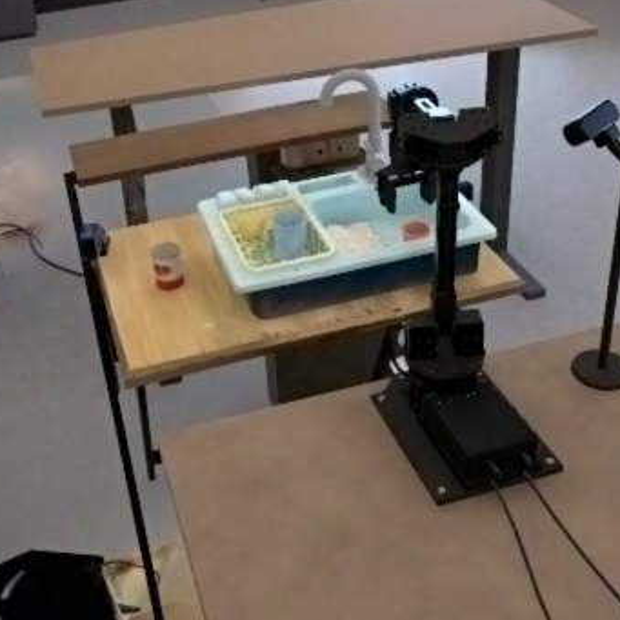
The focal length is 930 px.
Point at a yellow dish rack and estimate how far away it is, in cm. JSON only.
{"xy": [253, 224], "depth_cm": 143.5}
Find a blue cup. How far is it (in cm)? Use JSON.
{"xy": [291, 226], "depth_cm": 139.7}
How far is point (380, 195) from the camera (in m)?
1.351
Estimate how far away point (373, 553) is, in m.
1.003
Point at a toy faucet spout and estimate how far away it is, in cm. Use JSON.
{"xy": [379, 162], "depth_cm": 148.0}
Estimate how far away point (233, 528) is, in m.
1.050
